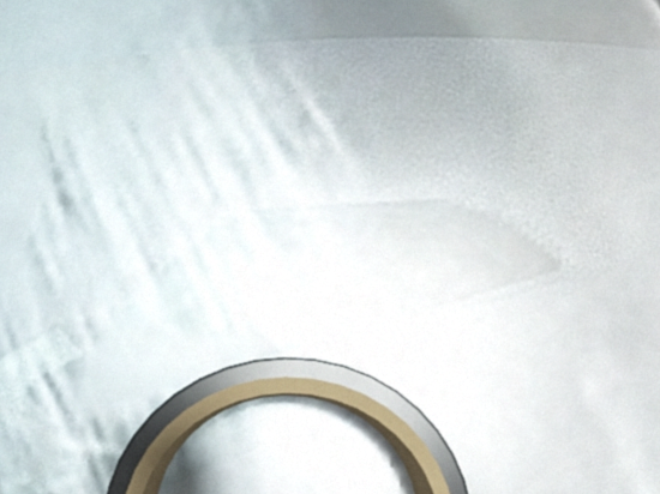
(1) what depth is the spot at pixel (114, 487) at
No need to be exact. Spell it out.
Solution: twelve centimetres
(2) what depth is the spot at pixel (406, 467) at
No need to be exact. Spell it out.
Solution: fifteen centimetres
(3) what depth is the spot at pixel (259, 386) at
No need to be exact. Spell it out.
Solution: thirteen centimetres
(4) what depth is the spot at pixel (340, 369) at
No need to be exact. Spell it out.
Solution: thirteen centimetres
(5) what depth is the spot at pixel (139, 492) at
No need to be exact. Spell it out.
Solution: twelve centimetres
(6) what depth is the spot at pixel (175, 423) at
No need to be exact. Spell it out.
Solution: twelve centimetres
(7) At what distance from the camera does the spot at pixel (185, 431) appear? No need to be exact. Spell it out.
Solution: twelve centimetres
